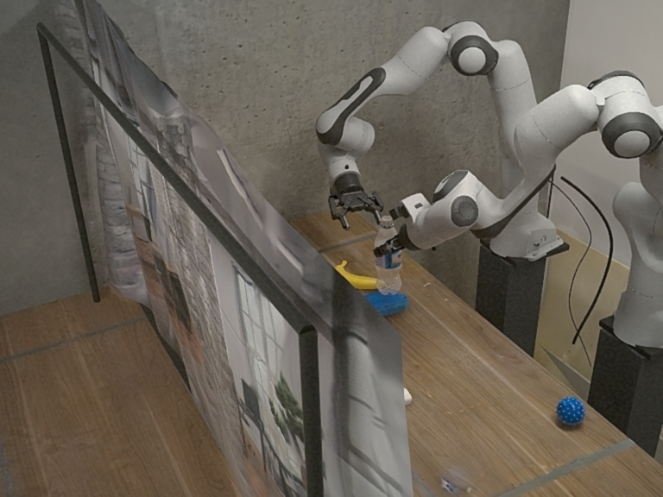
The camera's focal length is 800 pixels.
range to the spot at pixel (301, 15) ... 2.30 m
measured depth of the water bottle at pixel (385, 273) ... 2.04 m
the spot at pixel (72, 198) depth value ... 2.14 m
